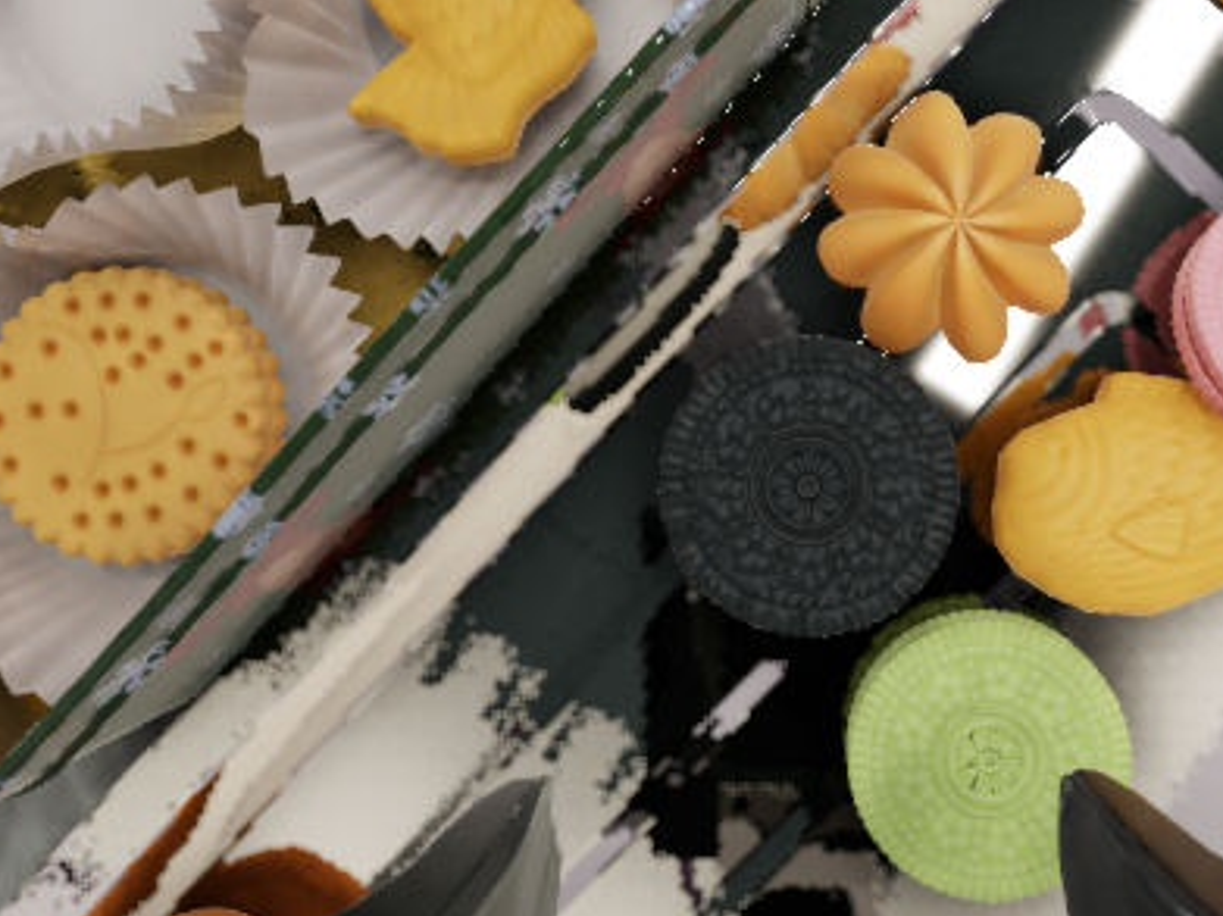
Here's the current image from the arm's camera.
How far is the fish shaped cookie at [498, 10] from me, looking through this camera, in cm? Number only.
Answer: 16.5
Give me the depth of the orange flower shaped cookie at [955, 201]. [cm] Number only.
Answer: 17.0
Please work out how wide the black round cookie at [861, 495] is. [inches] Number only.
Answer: 1.8
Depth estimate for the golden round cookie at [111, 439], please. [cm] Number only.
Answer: 17.8
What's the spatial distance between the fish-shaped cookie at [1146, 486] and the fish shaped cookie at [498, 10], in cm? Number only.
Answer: 11.8
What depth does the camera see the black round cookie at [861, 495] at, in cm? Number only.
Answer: 17.2
